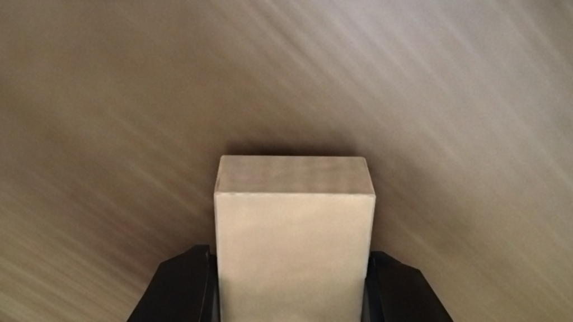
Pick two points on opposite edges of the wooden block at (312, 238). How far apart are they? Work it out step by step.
True size ≈ 3.0 cm
Edges: (215, 238), (370, 238)
Size in pixels = 370 − 215 = 155 px
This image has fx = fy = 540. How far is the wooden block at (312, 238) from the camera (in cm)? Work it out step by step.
Distance from the camera = focal length × true size ÷ size in pixels = 540 × 3.0 ÷ 155 = 10.5 cm
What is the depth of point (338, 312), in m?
0.113
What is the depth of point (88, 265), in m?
0.135
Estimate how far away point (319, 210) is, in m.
0.101
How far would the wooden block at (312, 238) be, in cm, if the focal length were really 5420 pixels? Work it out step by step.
Distance from the camera = focal length × true size ÷ size in pixels = 5420 × 3.0 ÷ 155 = 104.9 cm
